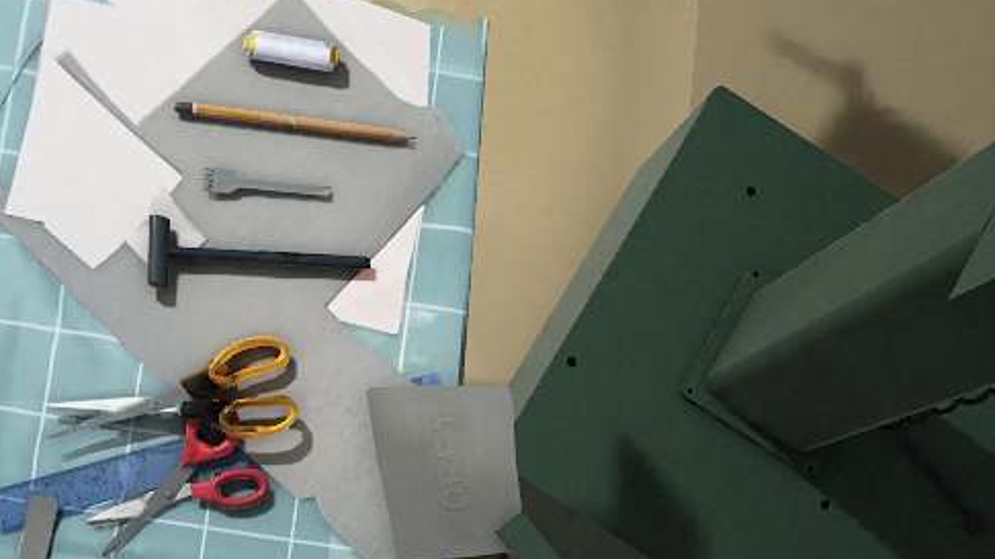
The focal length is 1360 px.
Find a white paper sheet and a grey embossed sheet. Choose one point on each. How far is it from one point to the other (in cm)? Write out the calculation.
White paper sheet: at (66, 127), depth ≈ 97.6 cm
Grey embossed sheet: at (461, 482), depth ≈ 94.3 cm
Difference in the image plane ≈ 37.9 cm
Depth difference = 97.6 - 94.3 = 3.3 cm
Distance = √(difference in the image plane² + depth difference²) = √(37.9² + 3.3²) = 38.0 cm
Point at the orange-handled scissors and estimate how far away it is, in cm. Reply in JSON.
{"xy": [142, 406], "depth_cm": 94.1}
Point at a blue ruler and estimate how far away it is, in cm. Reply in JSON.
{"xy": [109, 471], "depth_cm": 94.5}
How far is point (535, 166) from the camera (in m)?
1.907
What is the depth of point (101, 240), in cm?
96.7
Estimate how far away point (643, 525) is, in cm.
152.2
